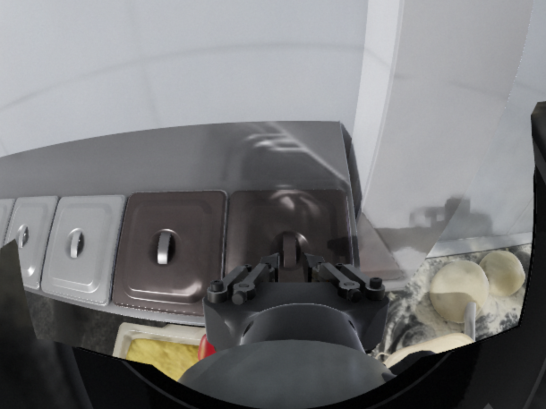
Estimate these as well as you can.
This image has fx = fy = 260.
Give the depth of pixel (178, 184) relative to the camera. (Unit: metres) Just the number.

0.376

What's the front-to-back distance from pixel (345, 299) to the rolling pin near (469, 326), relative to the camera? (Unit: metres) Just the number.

0.319

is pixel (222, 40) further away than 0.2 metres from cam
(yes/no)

yes

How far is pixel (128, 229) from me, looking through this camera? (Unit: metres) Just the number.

0.342

